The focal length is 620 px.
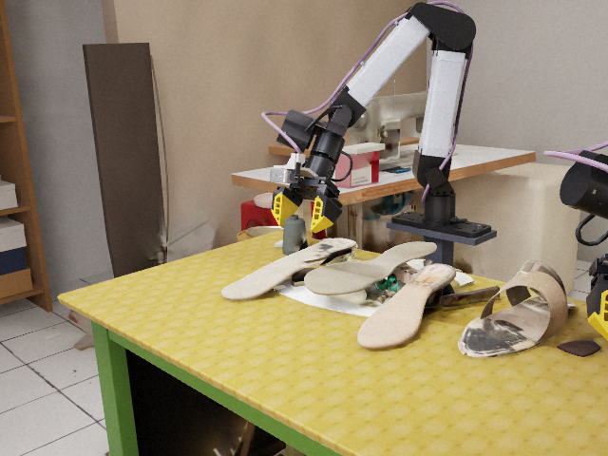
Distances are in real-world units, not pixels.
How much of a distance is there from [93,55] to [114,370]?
5.315 feet

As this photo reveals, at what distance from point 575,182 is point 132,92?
6.639 ft

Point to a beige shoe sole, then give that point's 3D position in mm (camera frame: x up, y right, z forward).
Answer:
(260, 282), at (-87, -68, 987)

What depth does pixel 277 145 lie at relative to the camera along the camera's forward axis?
117.31 inches

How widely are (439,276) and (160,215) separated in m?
1.91

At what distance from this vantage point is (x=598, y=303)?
726 millimetres

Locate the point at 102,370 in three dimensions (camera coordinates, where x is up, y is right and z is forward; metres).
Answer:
(-0.241, -0.343, 1.058)

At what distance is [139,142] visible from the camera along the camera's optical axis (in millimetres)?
2508

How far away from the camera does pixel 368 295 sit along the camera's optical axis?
3.136 feet

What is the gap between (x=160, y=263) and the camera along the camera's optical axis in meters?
2.68

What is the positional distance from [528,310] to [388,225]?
0.50 metres

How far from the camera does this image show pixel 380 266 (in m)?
0.96

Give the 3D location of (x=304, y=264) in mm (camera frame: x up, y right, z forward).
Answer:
(-58, 1, 987)

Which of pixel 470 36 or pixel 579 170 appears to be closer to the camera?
pixel 579 170

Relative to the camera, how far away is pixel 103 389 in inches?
42.29

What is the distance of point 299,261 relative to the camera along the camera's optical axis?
39.27 inches

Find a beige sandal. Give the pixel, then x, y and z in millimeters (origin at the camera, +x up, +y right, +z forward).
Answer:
(496,339), at (-140, 241, 781)

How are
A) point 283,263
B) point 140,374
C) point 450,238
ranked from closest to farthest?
point 283,263 < point 140,374 < point 450,238

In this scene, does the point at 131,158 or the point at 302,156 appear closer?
the point at 302,156

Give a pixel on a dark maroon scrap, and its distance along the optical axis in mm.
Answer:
[575,346], 765 mm
